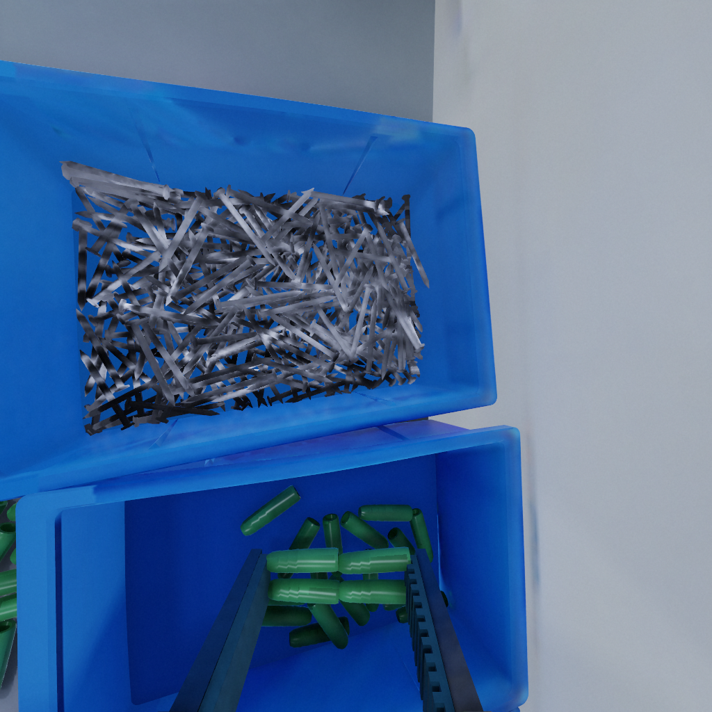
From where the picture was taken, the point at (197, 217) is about 120mm away.
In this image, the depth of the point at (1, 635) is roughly 102mm.
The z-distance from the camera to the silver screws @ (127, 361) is 112mm.
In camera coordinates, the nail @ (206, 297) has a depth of 110mm.
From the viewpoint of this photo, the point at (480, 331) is 113mm away.
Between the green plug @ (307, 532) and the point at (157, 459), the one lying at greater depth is the green plug @ (307, 532).
